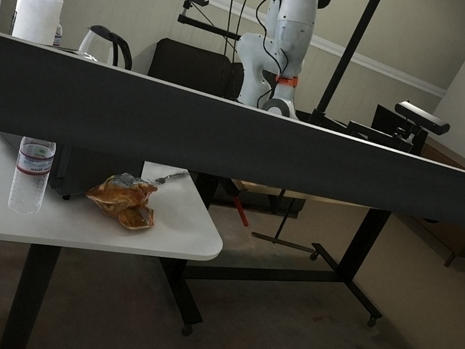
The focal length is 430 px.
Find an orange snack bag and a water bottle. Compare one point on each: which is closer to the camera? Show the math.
Orange snack bag: at (134, 197), depth ≈ 94.9 cm
Water bottle: at (24, 184), depth ≈ 85.0 cm
Compare the depths: 85.0 < 94.9
Closer: water bottle
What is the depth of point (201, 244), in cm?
104.1
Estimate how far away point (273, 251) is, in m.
2.683
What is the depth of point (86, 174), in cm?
97.0
